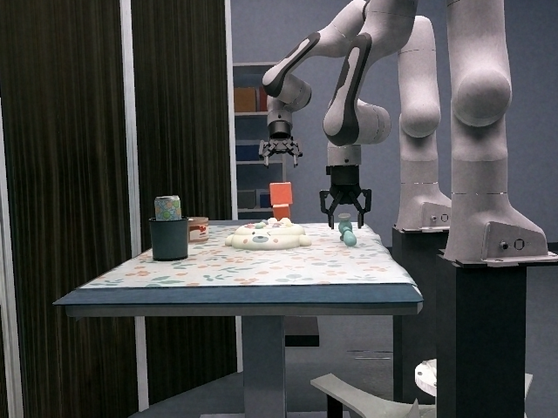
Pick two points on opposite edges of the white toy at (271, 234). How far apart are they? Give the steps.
Physical size ≈ 18.6 cm
Edges: (234, 234), (306, 234)
Size in the image = 306 − 234 = 72 px
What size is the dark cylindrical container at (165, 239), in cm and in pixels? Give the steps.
Physical size ≈ 9.2 cm
Edges: (168, 220), (171, 261)
Size in the image = √((171 − 168)² + (261 − 220)²) = 41 px
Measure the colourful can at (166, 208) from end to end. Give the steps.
Physical size ≈ 5.6 cm
Edges: (155, 208), (180, 208)
Size in the image = 180 − 155 = 25 px
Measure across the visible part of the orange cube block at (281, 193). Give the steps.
Physical size ≈ 6.6 cm
Edges: (270, 194), (291, 193)
Size in the image = √((291 − 270)² + (194 − 193)²) = 21 px
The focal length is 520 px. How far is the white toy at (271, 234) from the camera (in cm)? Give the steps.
Distance from the camera = focal length × physical size / size in the image = 520 × 18.6 / 72 = 134.3 cm
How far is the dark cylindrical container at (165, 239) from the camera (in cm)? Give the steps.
Distance from the camera = focal length × physical size / size in the image = 520 × 9.2 / 41 = 116.7 cm
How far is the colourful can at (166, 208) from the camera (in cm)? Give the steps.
Distance from the camera = focal length × physical size / size in the image = 520 × 5.6 / 25 = 116.5 cm
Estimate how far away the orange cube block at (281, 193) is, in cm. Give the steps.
Distance from the camera = focal length × physical size / size in the image = 520 × 6.6 / 21 = 163.4 cm
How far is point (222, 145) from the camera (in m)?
2.236
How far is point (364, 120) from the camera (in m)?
1.224
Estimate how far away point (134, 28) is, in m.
1.927
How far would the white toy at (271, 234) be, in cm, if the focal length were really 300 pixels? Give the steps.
Distance from the camera = focal length × physical size / size in the image = 300 × 18.6 / 72 = 77.5 cm
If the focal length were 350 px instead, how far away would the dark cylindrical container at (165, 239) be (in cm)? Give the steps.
Distance from the camera = focal length × physical size / size in the image = 350 × 9.2 / 41 = 78.5 cm
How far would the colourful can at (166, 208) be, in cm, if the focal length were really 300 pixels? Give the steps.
Distance from the camera = focal length × physical size / size in the image = 300 × 5.6 / 25 = 67.2 cm
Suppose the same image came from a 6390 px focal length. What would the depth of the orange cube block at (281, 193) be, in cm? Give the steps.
Distance from the camera = focal length × physical size / size in the image = 6390 × 6.6 / 21 = 2008.3 cm
